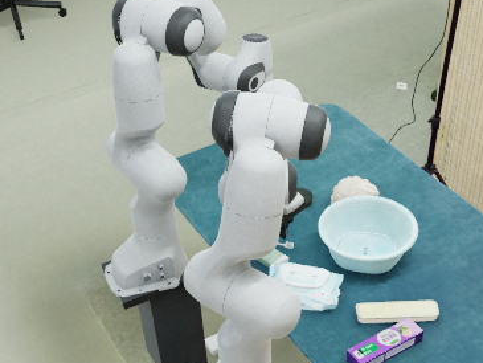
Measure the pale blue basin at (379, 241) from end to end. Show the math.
Real size ≈ 25.1 cm
Edges: (319, 233), (417, 233)
Size in pixels = 417 - 319 = 98 px
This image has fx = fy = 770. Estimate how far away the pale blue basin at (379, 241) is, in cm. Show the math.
Distance = focal length * real size / size in pixels = 770 * 25.1 / 98 = 197.2 cm
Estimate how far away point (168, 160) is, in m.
1.763
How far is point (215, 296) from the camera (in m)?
1.478
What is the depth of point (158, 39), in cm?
163.2
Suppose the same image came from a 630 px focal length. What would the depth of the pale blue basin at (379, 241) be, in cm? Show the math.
Distance = focal length * real size / size in pixels = 630 * 25.1 / 98 = 161.4 cm
